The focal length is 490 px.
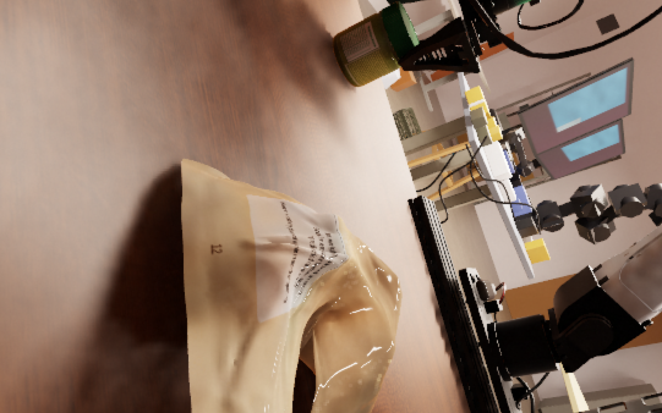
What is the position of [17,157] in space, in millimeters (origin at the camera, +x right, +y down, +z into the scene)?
(-110, -17, 166)

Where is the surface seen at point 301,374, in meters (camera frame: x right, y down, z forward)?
(-0.017, 0.096, 0.284)

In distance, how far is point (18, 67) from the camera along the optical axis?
17.8cm

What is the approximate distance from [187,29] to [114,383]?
21.0 cm

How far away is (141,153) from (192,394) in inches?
4.75

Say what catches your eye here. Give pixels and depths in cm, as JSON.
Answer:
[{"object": "small jar", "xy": [364, 47], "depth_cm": 53.7}]

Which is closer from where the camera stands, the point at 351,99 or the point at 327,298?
the point at 327,298

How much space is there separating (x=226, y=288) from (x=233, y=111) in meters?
0.17

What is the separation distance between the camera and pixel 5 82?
0.17 metres

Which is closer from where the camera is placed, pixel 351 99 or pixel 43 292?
pixel 43 292

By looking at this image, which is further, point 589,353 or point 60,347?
point 589,353

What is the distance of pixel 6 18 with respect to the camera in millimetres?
180

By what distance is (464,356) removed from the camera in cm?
58.5

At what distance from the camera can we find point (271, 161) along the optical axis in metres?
0.34

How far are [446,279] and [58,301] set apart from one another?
19.52 inches

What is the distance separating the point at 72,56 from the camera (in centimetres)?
20.4

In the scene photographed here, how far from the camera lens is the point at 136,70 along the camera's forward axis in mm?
238

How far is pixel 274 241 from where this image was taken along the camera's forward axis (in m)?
0.19
